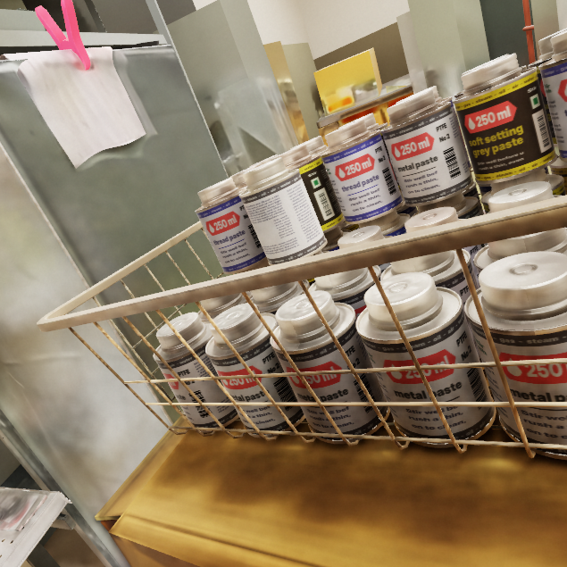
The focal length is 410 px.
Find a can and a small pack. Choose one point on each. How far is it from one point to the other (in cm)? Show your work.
Can: pixel (359, 199), depth ≈ 42.4 cm
Small pack: pixel (17, 512), depth ≈ 80.9 cm
Gap across the image ≈ 79.7 cm
Depth gap = 80.9 − 42.4 = 38.5 cm
Total distance = √(gap across the image² + depth gap²) = √(79.7² + 38.5²) = 88.5 cm
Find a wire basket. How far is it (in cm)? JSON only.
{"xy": [520, 222], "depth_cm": 13.6}
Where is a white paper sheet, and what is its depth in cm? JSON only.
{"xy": [73, 112], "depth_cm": 57.4}
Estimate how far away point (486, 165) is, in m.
0.369
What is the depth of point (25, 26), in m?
1.232
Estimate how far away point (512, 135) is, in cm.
34.5
